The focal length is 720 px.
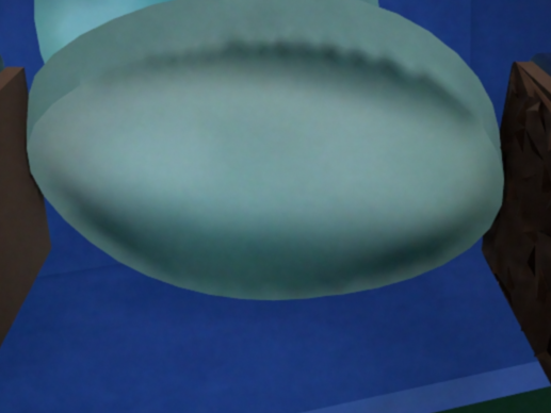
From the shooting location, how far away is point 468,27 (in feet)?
0.443

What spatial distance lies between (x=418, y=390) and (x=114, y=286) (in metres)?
0.055

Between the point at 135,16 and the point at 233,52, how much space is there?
12mm

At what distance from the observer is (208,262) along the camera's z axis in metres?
0.089

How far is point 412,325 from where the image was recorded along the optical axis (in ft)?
0.356

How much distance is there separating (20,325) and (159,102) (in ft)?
0.172

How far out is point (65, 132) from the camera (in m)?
0.080

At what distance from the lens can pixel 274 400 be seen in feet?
0.307

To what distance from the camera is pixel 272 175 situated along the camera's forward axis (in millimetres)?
83

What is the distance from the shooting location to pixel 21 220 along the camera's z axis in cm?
8.0

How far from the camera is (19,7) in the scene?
113 mm

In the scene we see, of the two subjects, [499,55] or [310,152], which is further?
[499,55]

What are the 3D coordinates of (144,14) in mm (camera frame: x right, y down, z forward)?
(-14, -21, 78)

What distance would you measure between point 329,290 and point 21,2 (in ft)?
0.222

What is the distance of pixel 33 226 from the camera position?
84 mm

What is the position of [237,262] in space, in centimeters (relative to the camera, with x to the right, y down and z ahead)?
(-0.5, 0.7, 8.9)

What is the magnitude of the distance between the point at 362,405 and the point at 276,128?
39mm

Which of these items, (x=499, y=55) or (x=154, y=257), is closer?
(x=154, y=257)

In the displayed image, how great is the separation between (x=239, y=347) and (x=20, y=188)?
1.61 inches

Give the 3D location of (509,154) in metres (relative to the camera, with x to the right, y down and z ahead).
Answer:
(0.027, -0.006, 0.083)

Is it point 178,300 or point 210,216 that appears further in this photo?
point 178,300
